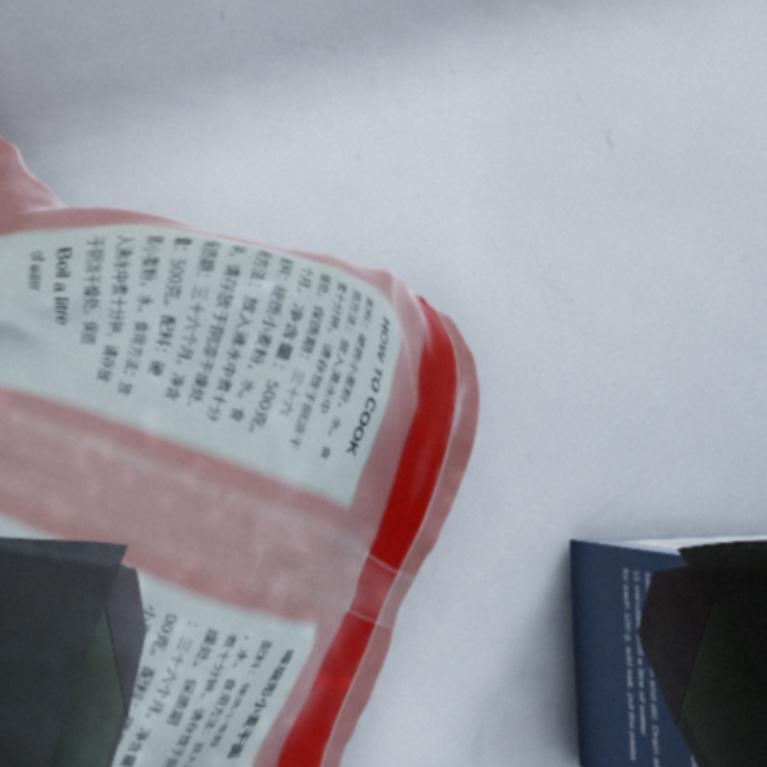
how much to move the arm left or right and up or down so it lines up with pixel [682, 40]
Report lengths in centimeters.
Answer: 13.4 cm right and 3.1 cm up in the gripper frame.
Is the gripper more to the left than pixel [149, 47] is?
Answer: no
What's the camera's distance to pixel [149, 47] (centimeters)?
Answer: Pixel [149, 47] sits about 26.1 cm away.
wrist view, fingers at pixel [149, 47], up or down?
Answer: It has to go up to point at pixel [149, 47].
Would pixel [682, 40] remain out ahead of the end effector after it moves 11 cm forward?
Answer: yes
